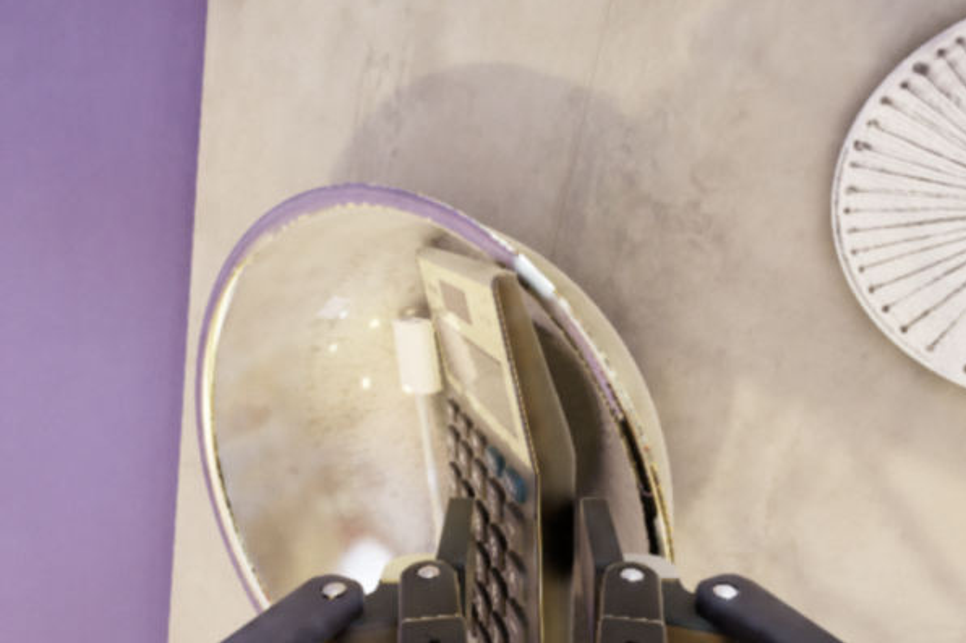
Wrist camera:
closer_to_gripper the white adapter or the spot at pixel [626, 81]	the white adapter
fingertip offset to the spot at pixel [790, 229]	right 8 centimeters; up 8 centimeters; forward 3 centimeters
